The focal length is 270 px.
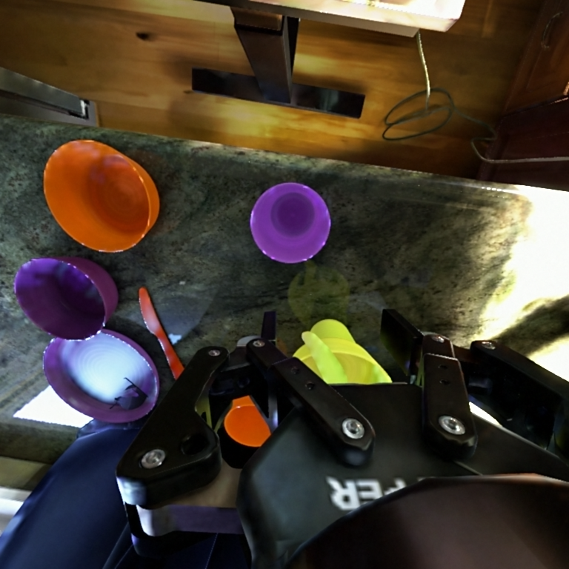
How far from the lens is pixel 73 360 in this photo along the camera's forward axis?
439 millimetres

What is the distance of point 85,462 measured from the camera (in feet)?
1.38

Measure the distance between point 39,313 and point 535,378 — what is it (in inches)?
20.03

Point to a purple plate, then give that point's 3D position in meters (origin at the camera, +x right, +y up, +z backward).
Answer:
(110, 353), at (-0.282, -0.112, -0.430)

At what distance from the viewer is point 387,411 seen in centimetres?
8.1

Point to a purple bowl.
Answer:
[77,289]

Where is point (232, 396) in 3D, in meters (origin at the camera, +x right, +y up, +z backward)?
(-0.022, -0.047, -0.112)

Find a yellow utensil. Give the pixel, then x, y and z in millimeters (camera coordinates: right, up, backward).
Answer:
(337, 375), at (51, -88, -254)

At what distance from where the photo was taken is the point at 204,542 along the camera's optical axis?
0.42 metres

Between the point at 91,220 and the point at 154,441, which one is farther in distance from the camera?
the point at 91,220

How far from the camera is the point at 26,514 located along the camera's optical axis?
36.0 centimetres

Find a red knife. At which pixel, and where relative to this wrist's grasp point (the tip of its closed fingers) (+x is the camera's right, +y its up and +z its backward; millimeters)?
(152,317), offset (-224, -26, -228)

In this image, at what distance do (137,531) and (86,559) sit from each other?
0.44 m

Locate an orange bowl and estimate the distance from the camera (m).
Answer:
(78, 187), 0.325 m

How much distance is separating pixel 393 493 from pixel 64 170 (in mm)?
406

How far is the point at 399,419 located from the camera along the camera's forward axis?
7.8cm

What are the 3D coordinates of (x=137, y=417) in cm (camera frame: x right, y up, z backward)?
(-25.0, -22.6, -45.1)

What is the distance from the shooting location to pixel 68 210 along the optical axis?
0.32 meters

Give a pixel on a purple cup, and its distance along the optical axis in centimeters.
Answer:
(299,230), 33.9 centimeters

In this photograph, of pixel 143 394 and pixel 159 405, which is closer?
pixel 159 405

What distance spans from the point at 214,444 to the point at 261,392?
53mm

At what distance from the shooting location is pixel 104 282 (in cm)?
35.3
